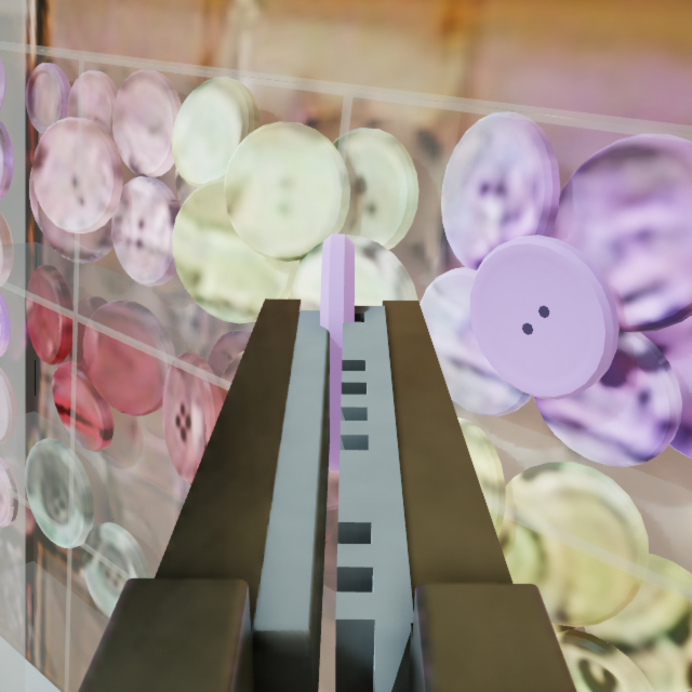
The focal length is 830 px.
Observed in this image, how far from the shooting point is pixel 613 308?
10.6cm

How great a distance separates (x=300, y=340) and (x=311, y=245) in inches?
2.81

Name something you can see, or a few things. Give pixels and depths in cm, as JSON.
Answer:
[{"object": "purple button", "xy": [554, 289], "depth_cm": 11.1}, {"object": "cream button", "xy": [283, 158], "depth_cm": 14.3}]

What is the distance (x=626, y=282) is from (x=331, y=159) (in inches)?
2.15

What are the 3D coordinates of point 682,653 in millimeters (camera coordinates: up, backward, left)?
(-44, -118, -48)

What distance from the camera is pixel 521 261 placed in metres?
0.113

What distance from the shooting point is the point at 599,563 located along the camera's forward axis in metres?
0.120

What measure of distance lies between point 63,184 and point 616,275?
0.129m

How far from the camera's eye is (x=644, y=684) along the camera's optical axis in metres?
0.118

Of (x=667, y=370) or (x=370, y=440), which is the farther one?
(x=667, y=370)

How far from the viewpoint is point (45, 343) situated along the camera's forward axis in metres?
0.211

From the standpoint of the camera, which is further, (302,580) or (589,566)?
(589,566)

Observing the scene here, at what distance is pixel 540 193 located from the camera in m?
0.113

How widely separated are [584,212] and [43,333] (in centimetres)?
14.8

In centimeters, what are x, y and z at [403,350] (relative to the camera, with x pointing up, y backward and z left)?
(0.0, -7.1, -0.5)

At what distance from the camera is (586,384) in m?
0.111

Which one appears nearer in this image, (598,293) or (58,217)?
(598,293)

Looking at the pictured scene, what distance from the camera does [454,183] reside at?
0.129 metres
